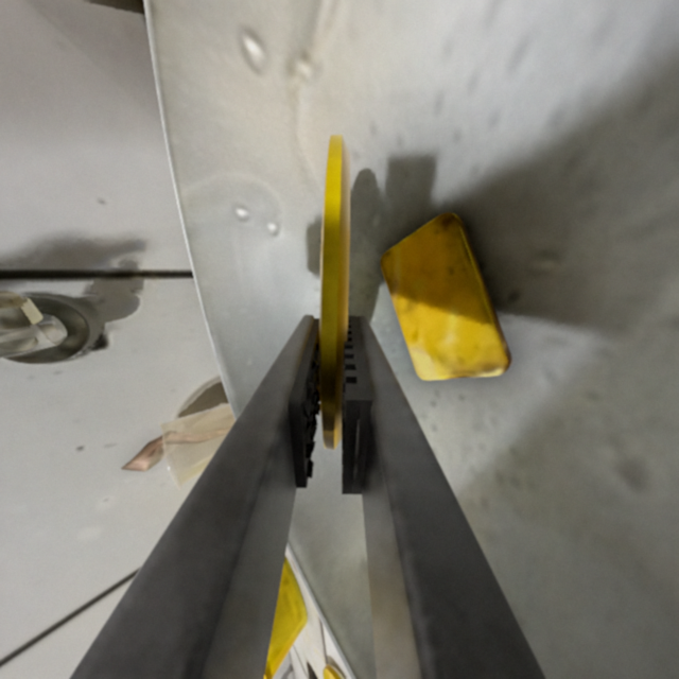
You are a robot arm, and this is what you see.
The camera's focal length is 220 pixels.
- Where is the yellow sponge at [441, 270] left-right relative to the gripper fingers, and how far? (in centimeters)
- Something like 7 cm to the right.
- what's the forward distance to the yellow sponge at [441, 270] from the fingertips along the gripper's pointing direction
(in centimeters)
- Approx. 8 cm.
